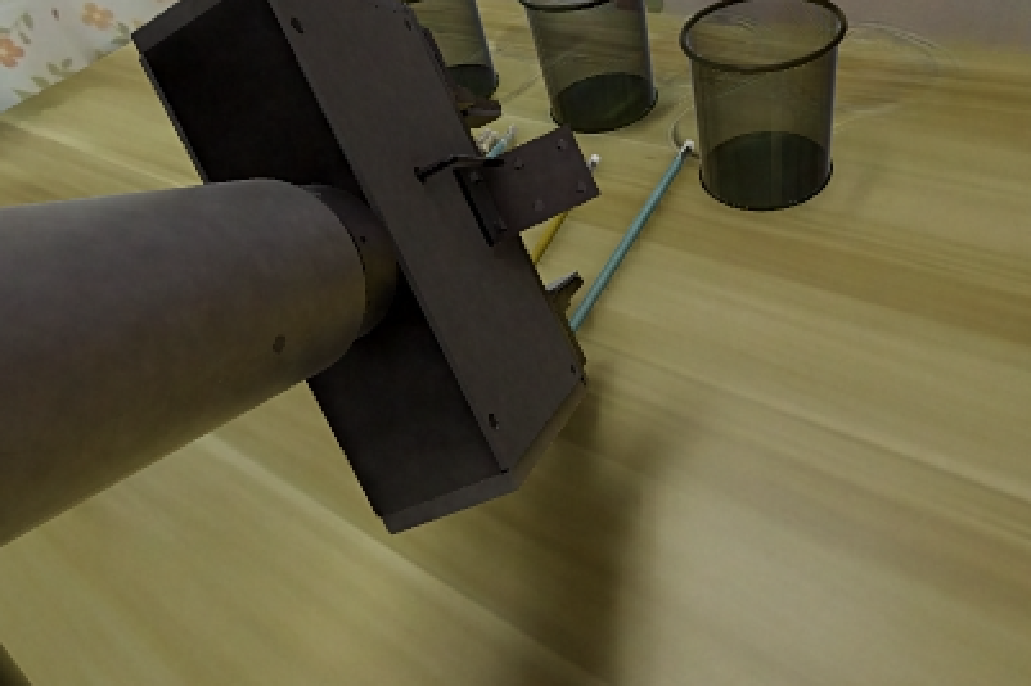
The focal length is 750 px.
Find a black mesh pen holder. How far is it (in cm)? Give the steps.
Position in the image: (597, 29)
Edges: (535, 47), (647, 38)
Span in pixels = sqrt((647 - 535)^2 + (47 - 38)^2) = 112 px
Actual span ≈ 7.8 cm
Distance from the camera = focal length * actual span / span in pixels = 750 * 7.8 / 112 = 52.2 cm
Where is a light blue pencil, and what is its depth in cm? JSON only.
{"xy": [644, 219], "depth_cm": 46.1}
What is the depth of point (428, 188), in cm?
21.8
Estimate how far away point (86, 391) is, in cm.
10.2
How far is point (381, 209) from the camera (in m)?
0.190
